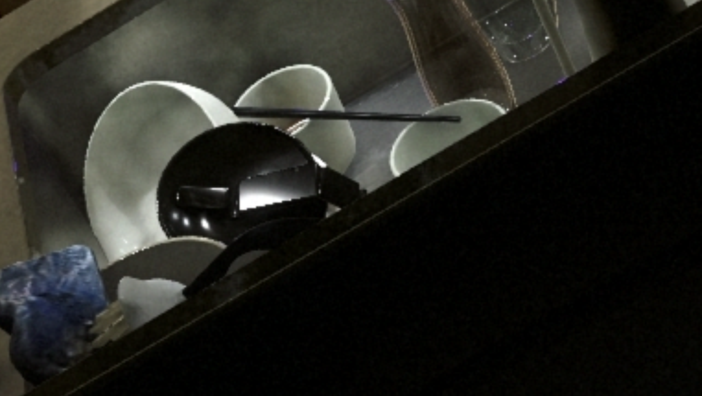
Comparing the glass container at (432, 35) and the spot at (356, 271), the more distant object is the glass container at (432, 35).
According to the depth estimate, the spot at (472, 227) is 60.0cm from the camera.
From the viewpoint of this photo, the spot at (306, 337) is 60.6cm away.
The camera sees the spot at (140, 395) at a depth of 59.7cm.
